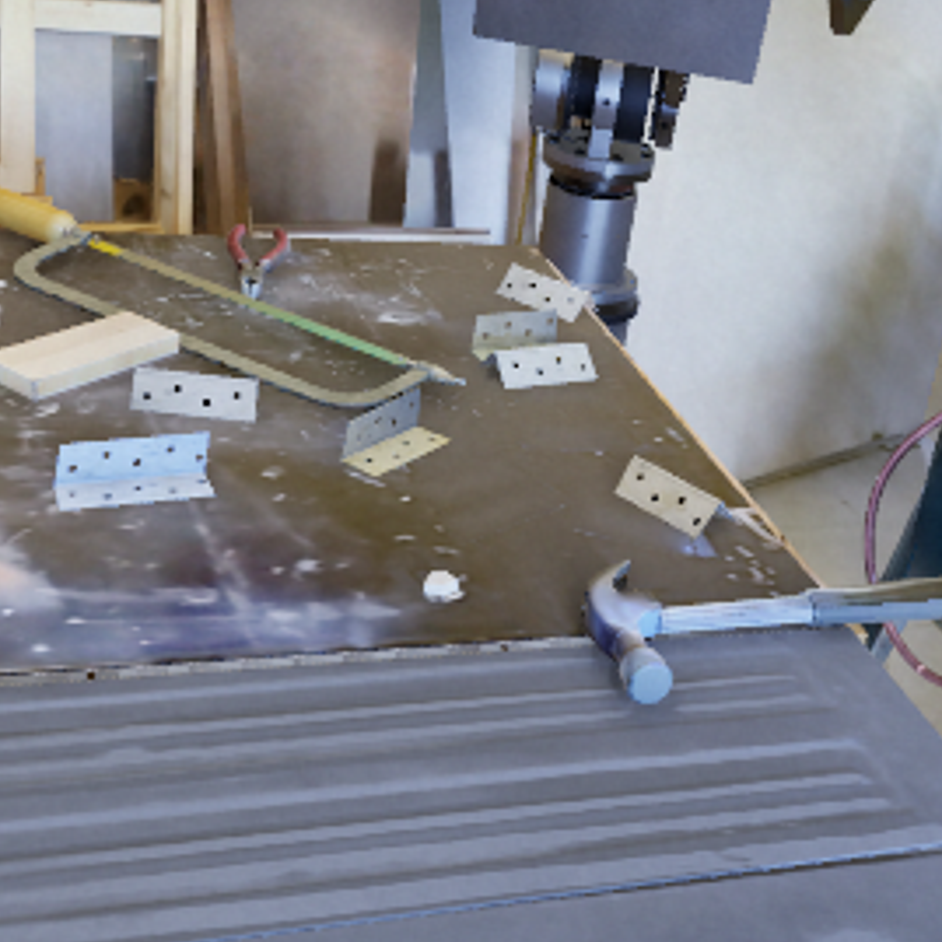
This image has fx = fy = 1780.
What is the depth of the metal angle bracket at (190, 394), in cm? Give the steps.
Real size ≈ 8.3 cm
Edges: (133, 388), (254, 401)
Apparent size = √((254 − 133)² + (401 − 388)²) = 122 px
Depth = focal length × real size / apparent size = 1780 × 8.3 / 122 = 121.1 cm
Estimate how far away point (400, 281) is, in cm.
154.1
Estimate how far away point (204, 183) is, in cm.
240.0
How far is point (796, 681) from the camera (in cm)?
106.3
